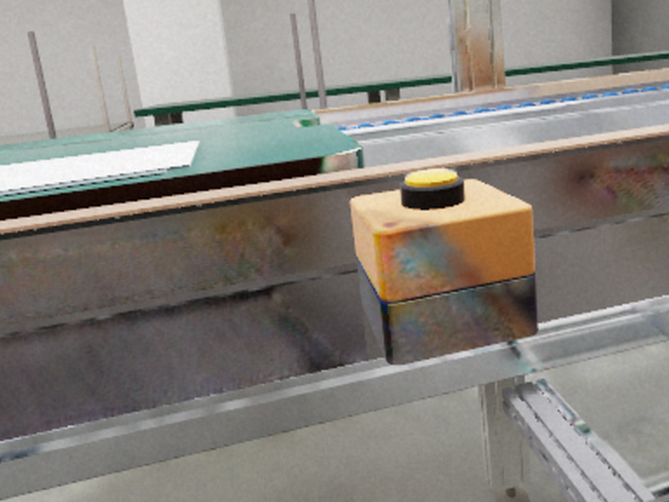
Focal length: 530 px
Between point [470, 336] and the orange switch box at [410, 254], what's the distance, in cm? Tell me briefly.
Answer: Estimated: 4.8 cm.
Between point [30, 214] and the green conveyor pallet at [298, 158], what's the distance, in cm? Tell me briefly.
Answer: Estimated: 14.6 cm.
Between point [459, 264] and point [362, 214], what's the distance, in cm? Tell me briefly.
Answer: Estimated: 5.1 cm.
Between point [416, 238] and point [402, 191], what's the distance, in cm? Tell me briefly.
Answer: Estimated: 3.5 cm.
